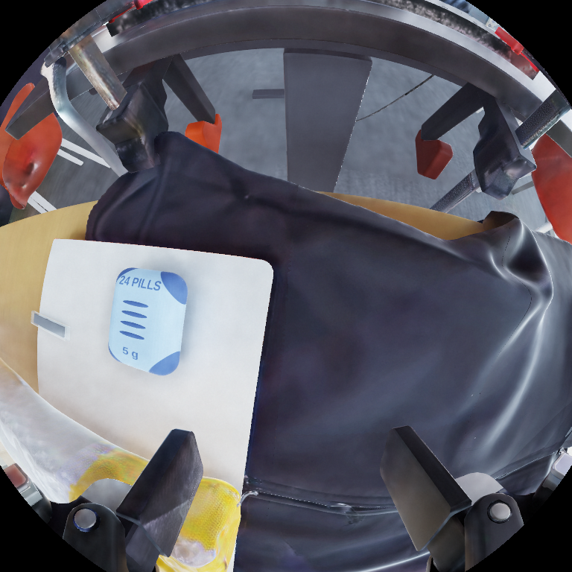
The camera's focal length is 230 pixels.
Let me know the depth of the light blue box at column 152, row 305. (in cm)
~9.3 centimetres

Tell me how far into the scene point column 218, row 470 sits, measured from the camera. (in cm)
~9.9 centimetres

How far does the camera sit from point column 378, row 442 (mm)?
~105 millimetres

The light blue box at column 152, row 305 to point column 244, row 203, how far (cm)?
~7.4 centimetres

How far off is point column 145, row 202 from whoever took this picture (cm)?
~12.9 centimetres

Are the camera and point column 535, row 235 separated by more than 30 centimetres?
no

